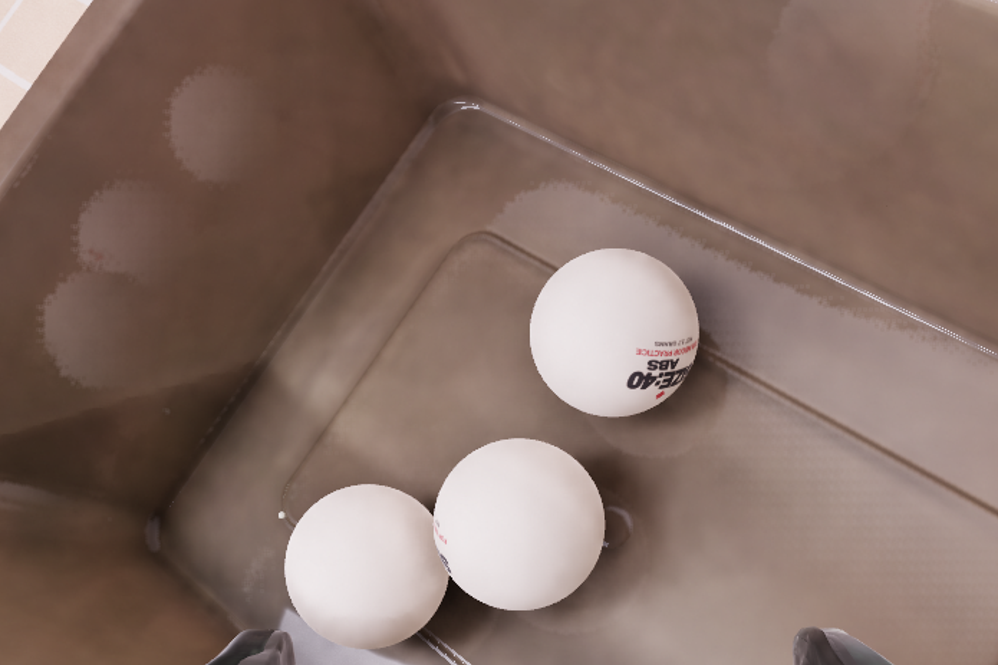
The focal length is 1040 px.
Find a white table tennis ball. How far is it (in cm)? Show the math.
Location: (547, 530)
Endpoints: (519, 438), (519, 610)
Apparent size = 610 - 438 = 172 px
Actual size ≈ 3.9 cm
Distance from the camera = focal length * actual size / apparent size = 1040 * 3.9 / 172 = 23.6 cm
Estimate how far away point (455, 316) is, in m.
0.290
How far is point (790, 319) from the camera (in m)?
0.256
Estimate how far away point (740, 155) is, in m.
0.244
